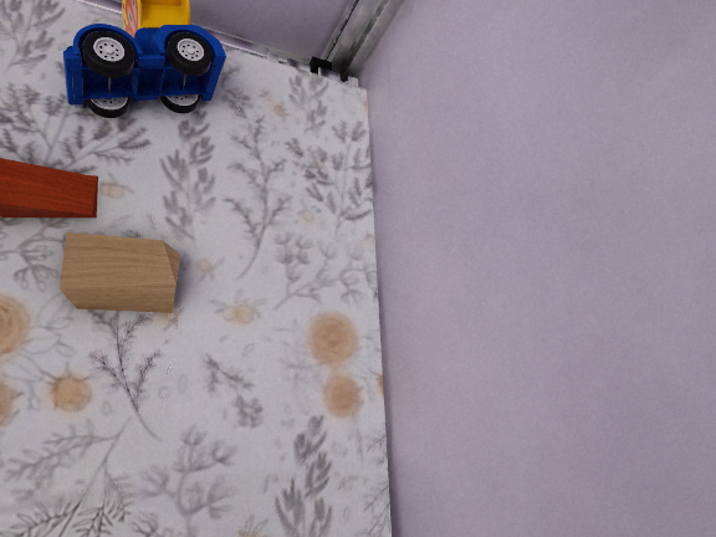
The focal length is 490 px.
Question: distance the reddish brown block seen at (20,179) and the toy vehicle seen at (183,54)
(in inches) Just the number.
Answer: 5

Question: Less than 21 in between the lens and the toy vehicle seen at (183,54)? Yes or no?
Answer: Yes

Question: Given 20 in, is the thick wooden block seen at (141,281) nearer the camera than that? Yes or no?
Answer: Yes

